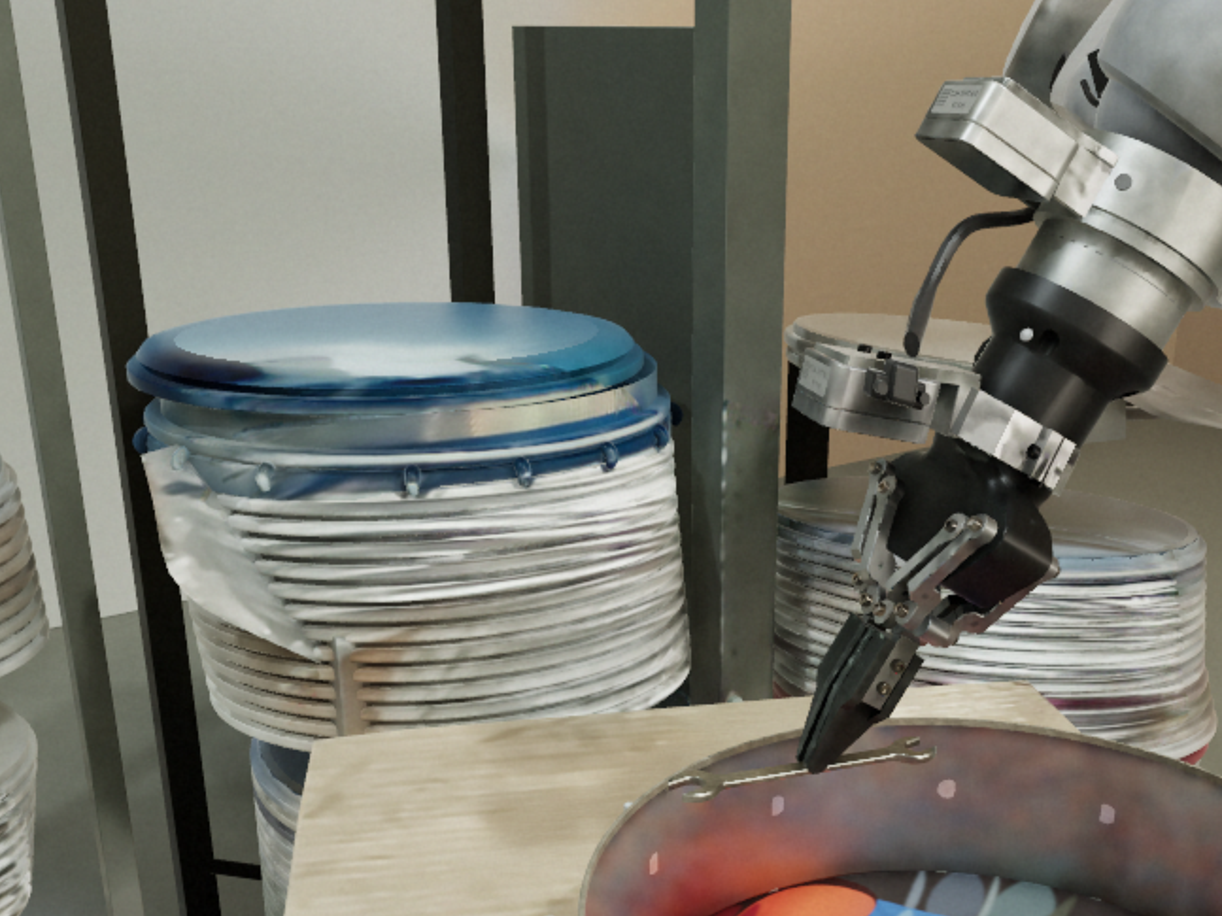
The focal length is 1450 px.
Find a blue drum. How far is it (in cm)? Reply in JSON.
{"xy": [276, 441], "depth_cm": 90.2}
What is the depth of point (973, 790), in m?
0.698
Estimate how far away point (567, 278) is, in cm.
130.9
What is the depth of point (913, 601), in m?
0.520
